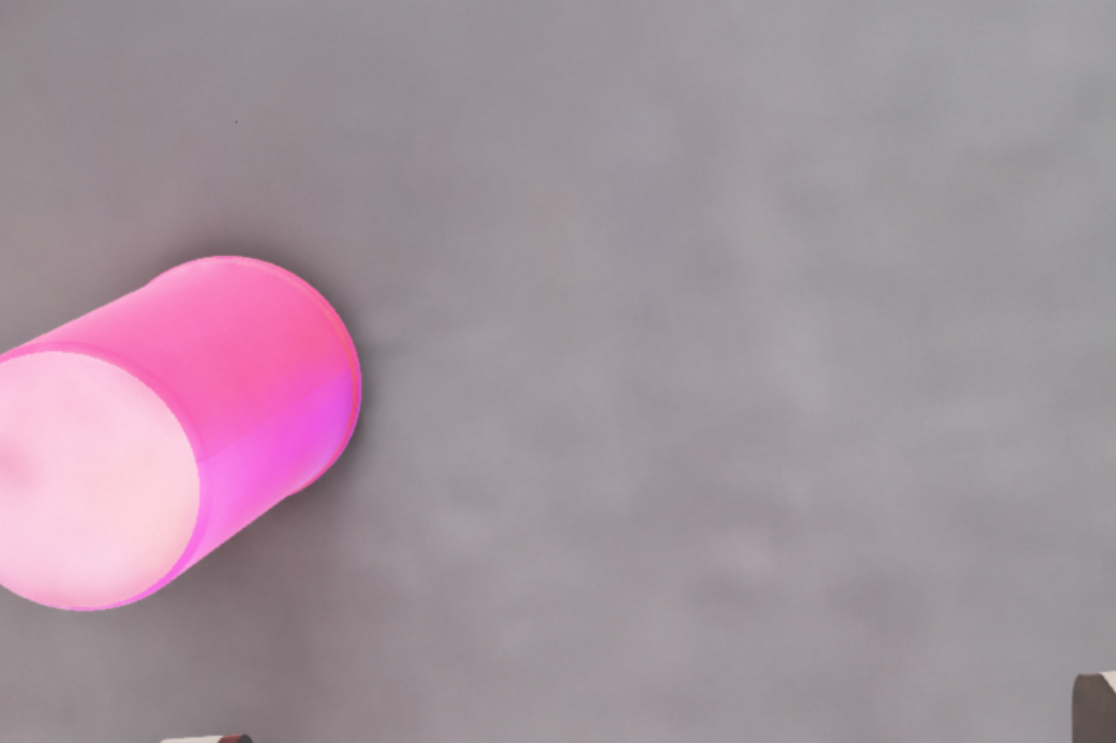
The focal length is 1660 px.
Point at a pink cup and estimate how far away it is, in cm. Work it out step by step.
Location: (31, 486)
Edges: (89, 313), (210, 551)
Size in pixels = √((210 − 89)² + (551 − 313)²) = 267 px
Actual size ≈ 2.9 cm
Distance = focal length × actual size ÷ size in pixels = 1660 × 2.9 ÷ 267 = 18.0 cm
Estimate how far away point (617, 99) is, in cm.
21.2
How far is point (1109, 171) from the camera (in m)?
0.213
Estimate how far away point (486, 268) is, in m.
0.217
